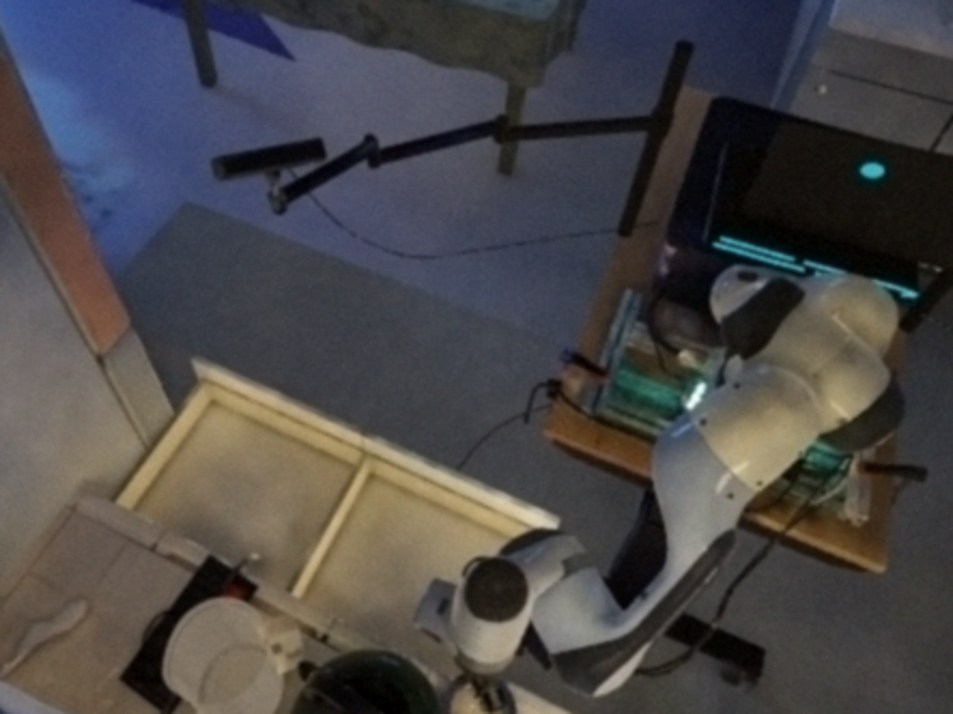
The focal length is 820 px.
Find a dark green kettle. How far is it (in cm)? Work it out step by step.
Position in the image: (422, 704)
Edge pixels: (292, 704), (441, 704)
Apparent span = 441 - 292 = 149 px
Physical span ≈ 19.9 cm
Distance from the camera = focal length × physical span / apparent span = 820 × 19.9 / 149 = 109.5 cm
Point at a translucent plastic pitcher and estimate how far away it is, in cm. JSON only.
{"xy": [218, 669], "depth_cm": 119.2}
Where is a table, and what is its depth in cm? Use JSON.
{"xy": [495, 11], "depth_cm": 261.0}
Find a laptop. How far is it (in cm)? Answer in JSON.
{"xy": [829, 220], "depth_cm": 149.0}
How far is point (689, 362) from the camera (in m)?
1.547
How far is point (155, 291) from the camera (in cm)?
279.4
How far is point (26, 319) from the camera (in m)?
1.121
